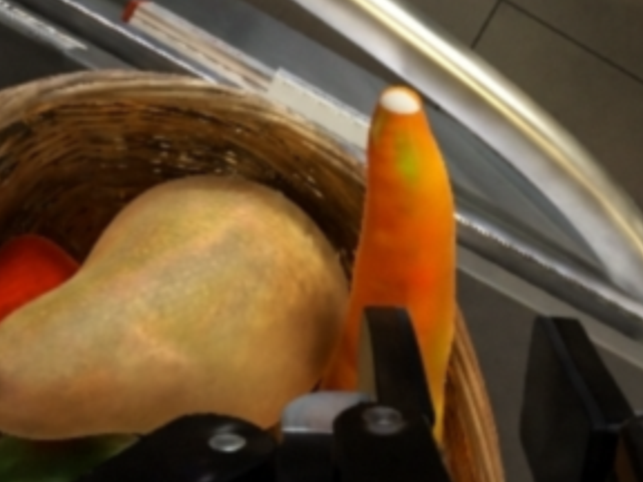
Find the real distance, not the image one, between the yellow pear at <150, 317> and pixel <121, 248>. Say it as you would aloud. twenty-one millimetres
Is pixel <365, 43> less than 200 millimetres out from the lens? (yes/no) no
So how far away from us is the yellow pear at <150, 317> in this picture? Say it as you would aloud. two hundred twenty-one millimetres
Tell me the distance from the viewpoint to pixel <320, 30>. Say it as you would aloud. one thousand one hundred thirty-nine millimetres
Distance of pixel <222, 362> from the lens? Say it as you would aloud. two hundred thirty-one millimetres
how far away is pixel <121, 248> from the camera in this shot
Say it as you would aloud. two hundred thirty-four millimetres
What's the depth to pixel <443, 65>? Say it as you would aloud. three hundred seventy-six millimetres
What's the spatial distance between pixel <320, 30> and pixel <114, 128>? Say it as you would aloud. eight hundred ninety-three millimetres
